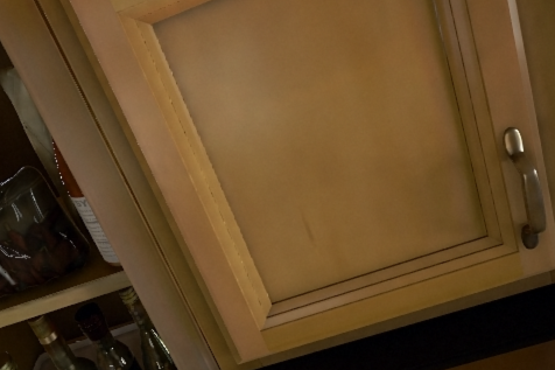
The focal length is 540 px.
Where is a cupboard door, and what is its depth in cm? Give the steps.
Location: (272, 134)
Opposite edges: (136, 157), (523, 41)
Apparent size = sqrt((523 - 136)^2 + (157 - 41)^2) = 404 px
Real size ≈ 32.3 cm
Depth = focal length * real size / apparent size = 540 * 32.3 / 404 = 43.2 cm
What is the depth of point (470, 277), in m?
0.506
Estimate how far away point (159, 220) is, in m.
0.511
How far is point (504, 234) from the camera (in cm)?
49.2
